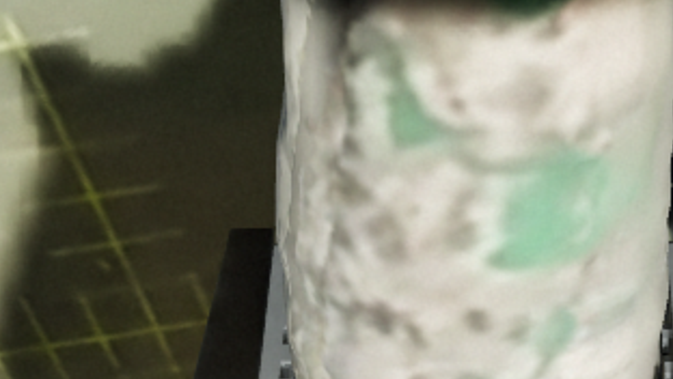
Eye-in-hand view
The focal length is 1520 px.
Distance, the point at (671,337) to the point at (548,113) (millimeters)? -> approximately 38 mm
Distance, the point at (303,61) to the point at (473,356) (millimeters)? -> approximately 33 mm
Distance, the point at (307,54) to the point at (622,214) (millimeters)? -> approximately 32 mm
Camera distance of the point at (548,113) (millimeters)? -> approximately 126 mm
Give the depth of the point at (303,61) relative to the camera. Answer in millimeters. -> approximately 128 mm
Which is nearest the camera out of the point at (307,54) and the point at (671,337)? -> the point at (307,54)
In this picture, how far from the camera is the point at (458,240) (millimeters)? -> approximately 132 mm
